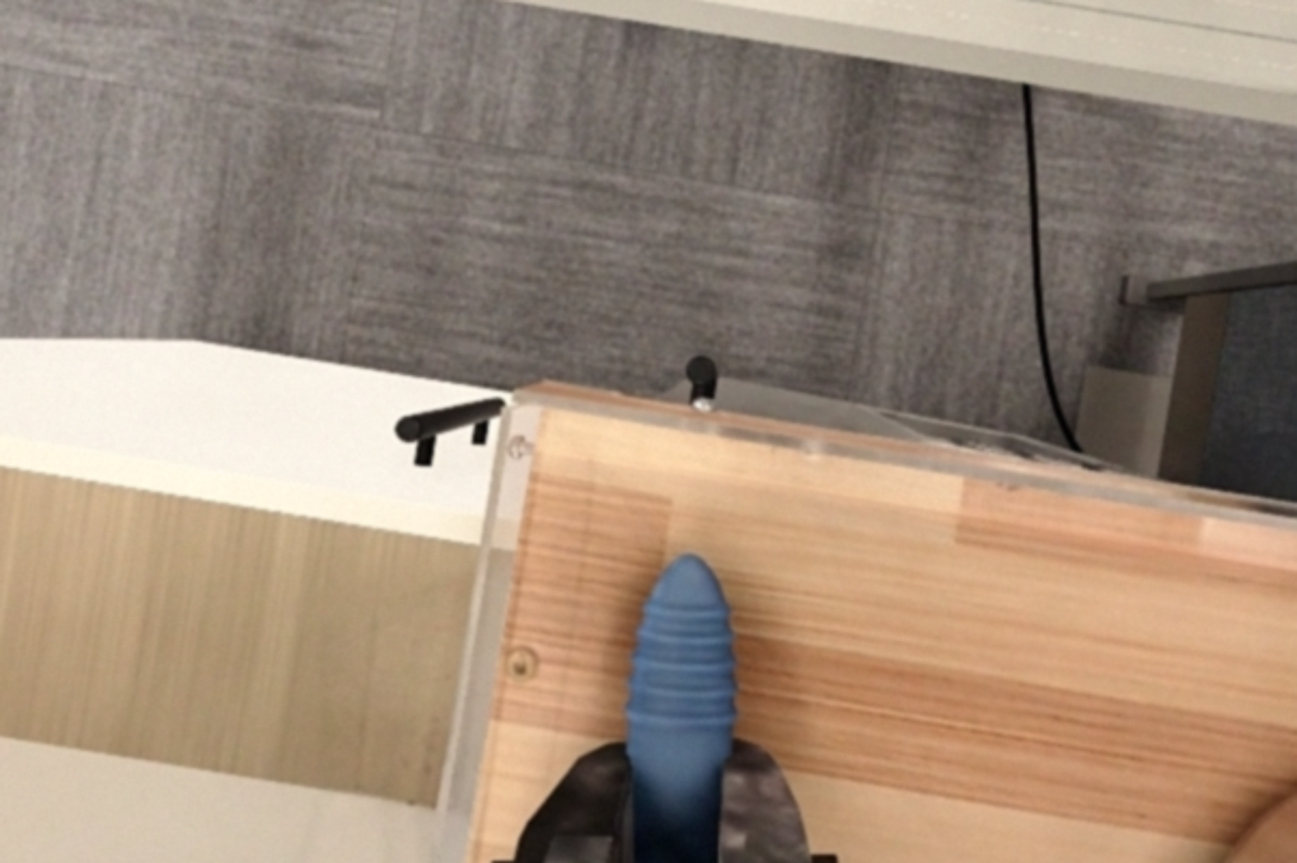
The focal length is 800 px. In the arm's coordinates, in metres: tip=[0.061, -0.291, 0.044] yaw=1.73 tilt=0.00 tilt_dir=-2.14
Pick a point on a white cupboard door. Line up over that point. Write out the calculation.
White cupboard door: at (238, 441)
Going straight down, the gripper lands at: (687, 746)
Offset right in the picture ≈ -0.216 m
Offset up in the picture ≈ 0.052 m
Picture right, in the arm's axes = (cos(yaw), sin(yaw)) = (cos(1.73), sin(1.73)) = (-0.159, 0.987)
Picture up, in the arm's axes = (-sin(yaw), cos(yaw)) = (-0.987, -0.159)
Move = offset right × picture right + offset up × picture up = -0.216 × (-0.159, 0.987) + 0.052 × (-0.987, -0.159) = (-0.017, -0.221) m
Goal = tip + move = (0.061, -0.291) + (-0.017, -0.221) = (0.044, -0.512) m
Length of the move = √((-0.017)² + (-0.221)²) = 0.222 m
Lined up to begin with (within 0.02 m)? 0.222 ≥ 0.02, so no
